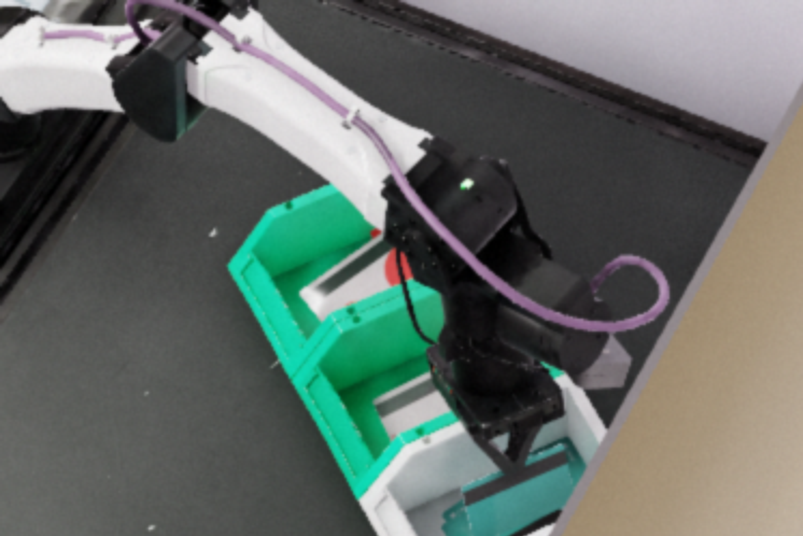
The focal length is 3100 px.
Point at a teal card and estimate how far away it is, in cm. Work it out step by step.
Position in the image: (541, 485)
Endpoints: (467, 516), (570, 472)
Apparent size = sqrt((570 - 467)^2 + (516 - 472)^2) = 112 px
Physical size: about 8.6 cm
Depth = focal length * physical size / apparent size = 3100 * 8.6 / 112 = 238.0 cm
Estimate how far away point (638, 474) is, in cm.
141.0
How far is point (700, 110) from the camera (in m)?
2.63
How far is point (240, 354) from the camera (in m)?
2.45
